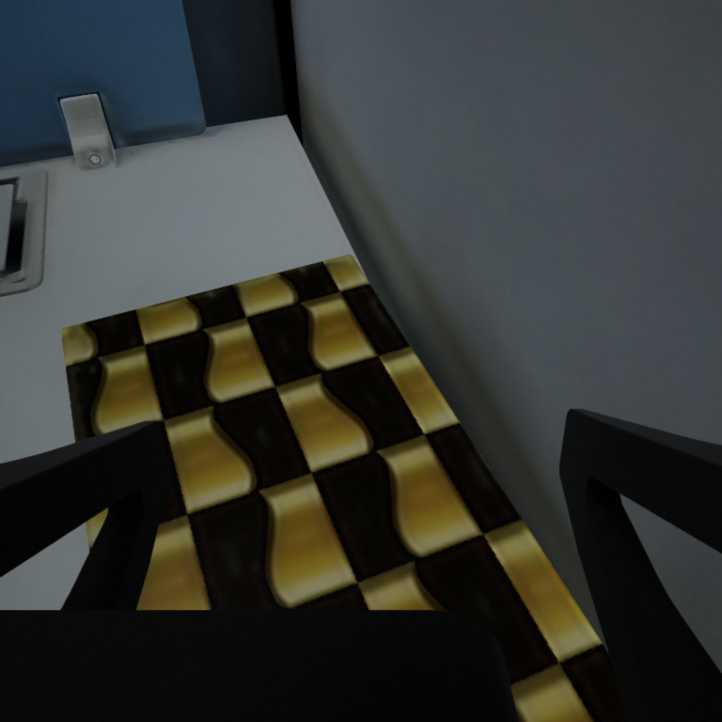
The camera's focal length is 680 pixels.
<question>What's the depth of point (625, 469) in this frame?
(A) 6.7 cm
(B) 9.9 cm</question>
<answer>(B)</answer>
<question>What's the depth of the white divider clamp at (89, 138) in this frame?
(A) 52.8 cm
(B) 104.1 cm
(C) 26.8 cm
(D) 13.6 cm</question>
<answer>(A)</answer>
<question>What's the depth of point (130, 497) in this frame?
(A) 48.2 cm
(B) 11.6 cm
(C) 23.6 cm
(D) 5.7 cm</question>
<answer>(B)</answer>
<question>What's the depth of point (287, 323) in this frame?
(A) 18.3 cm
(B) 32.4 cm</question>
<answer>(B)</answer>
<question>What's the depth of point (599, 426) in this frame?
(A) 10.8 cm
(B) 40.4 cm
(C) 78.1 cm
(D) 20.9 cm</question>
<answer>(A)</answer>
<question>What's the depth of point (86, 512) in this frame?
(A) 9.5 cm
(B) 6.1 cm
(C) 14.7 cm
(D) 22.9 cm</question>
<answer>(A)</answer>
